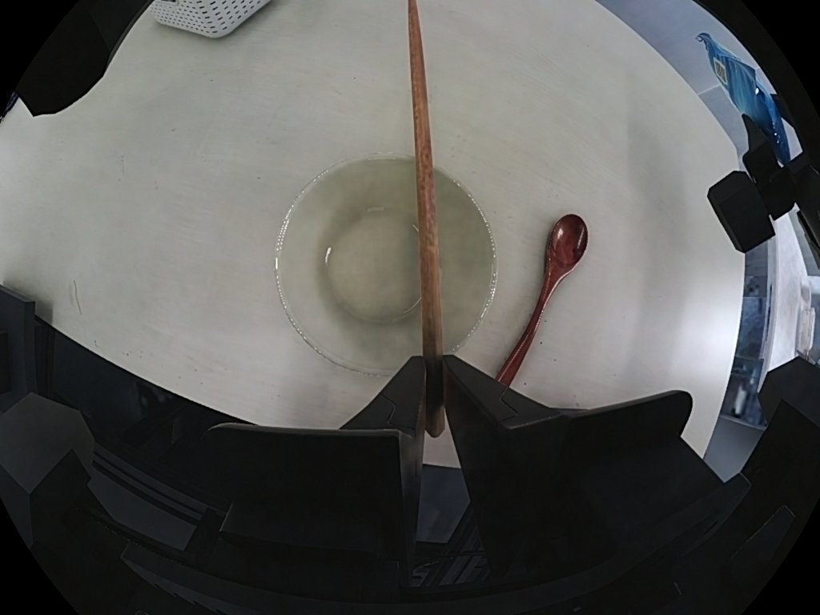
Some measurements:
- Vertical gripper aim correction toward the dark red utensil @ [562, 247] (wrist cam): Up.
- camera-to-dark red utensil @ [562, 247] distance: 24.8 centimeters.
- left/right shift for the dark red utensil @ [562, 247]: Right: 13.2 centimeters.
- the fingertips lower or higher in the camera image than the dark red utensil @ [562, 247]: Lower.
